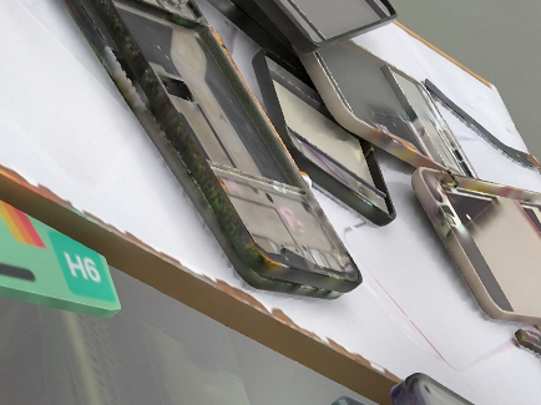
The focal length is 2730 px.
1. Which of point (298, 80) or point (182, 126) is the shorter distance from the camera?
point (182, 126)
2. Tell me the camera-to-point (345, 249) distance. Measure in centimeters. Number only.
106.3
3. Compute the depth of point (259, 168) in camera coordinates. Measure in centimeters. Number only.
106.7
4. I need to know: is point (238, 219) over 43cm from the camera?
Yes.
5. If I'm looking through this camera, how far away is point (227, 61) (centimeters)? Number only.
110.8
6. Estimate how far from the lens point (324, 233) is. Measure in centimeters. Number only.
106.5
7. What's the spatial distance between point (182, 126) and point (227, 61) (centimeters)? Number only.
9.2
